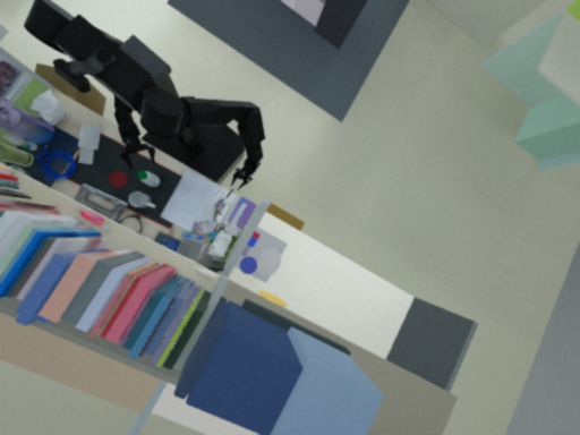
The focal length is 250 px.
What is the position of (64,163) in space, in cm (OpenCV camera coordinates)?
(-116.4, -27.7, 130.1)

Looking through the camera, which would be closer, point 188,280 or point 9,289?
point 9,289

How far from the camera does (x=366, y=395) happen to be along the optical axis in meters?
0.765

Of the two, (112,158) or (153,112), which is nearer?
(153,112)

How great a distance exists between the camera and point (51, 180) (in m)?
1.288

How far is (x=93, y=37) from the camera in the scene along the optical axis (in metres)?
0.762

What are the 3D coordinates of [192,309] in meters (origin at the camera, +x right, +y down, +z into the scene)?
(-0.275, 0.260, 0.710)

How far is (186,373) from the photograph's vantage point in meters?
0.663

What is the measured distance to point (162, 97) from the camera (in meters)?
0.824

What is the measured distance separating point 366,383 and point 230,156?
5.549 feet

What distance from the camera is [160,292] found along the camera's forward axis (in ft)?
2.270

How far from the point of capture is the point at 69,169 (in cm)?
130.2

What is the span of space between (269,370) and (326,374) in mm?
176

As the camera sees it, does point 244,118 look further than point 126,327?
Yes

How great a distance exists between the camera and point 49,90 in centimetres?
124.3

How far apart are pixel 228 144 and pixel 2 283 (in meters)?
1.552

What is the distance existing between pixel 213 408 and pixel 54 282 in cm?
51.8

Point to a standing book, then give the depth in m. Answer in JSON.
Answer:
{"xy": [138, 327], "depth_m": 0.679}
